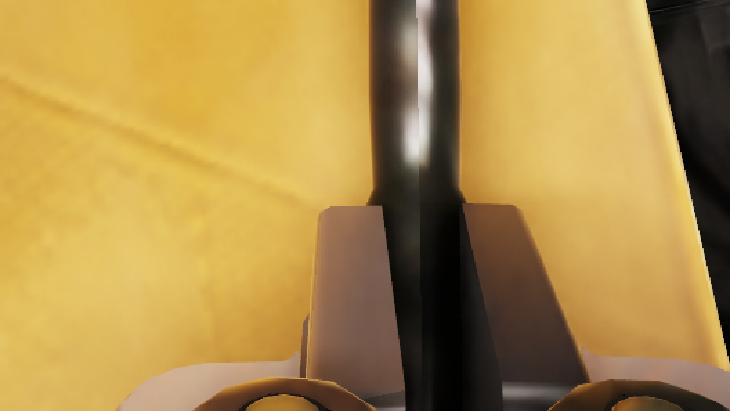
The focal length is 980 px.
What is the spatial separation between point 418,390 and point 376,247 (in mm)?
17

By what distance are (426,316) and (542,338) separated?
26 mm

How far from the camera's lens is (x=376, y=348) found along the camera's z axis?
0.222 ft

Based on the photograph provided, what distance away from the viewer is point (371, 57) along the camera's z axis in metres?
0.103

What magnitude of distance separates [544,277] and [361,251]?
1.5cm

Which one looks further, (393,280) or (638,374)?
(393,280)

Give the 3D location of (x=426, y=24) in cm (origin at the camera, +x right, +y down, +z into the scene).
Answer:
(0.6, -1.9, 10.0)

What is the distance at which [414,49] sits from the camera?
0.328 feet

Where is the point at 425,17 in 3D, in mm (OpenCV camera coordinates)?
(6, -19, 101)

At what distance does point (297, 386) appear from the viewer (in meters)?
0.057

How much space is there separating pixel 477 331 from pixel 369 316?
0.012 meters

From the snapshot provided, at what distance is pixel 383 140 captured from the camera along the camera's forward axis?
0.100 m

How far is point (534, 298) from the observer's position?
0.075m

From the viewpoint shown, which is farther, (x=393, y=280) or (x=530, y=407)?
(x=393, y=280)

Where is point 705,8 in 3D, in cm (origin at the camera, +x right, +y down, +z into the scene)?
(34.7, -20.0, 99.7)

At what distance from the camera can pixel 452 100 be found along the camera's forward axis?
101 mm

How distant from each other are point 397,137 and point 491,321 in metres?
0.032

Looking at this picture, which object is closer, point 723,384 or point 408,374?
point 723,384

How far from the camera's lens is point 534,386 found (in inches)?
2.49

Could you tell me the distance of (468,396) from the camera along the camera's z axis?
8.8cm
